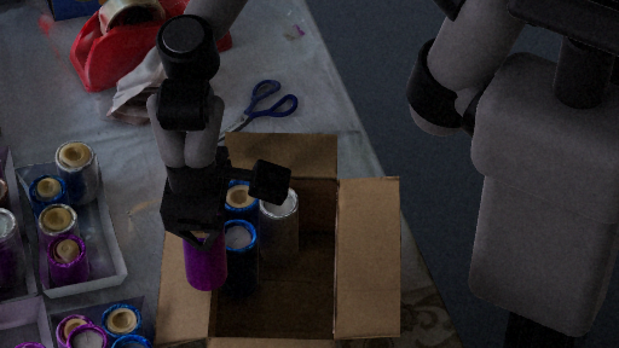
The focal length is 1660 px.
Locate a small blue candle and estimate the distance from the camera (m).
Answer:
(44, 189), 2.227 m

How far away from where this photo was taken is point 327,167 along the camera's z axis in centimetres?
217.0

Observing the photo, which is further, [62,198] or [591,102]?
[62,198]

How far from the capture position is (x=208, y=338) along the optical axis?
6.572 ft

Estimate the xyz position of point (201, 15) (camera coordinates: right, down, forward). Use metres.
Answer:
(-0.119, -0.175, 1.827)

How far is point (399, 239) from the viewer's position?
2085mm

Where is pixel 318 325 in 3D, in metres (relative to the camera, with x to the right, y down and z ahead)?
(0.012, 0.196, 2.148)

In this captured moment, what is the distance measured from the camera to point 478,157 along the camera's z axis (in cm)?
190.9

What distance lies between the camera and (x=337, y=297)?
6.693 ft

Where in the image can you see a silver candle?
(76, 155)

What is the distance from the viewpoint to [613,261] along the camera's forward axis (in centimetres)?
206.9

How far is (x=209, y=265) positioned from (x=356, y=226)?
0.728ft

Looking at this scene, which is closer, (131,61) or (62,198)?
(62,198)

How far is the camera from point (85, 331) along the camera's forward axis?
2.028 meters

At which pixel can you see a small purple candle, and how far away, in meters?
(67,255), 2.153 meters

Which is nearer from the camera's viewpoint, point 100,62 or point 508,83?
point 508,83

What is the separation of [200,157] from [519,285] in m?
0.497

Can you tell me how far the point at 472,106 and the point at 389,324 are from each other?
29.9 cm

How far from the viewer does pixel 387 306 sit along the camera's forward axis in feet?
6.645

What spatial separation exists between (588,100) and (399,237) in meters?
0.364
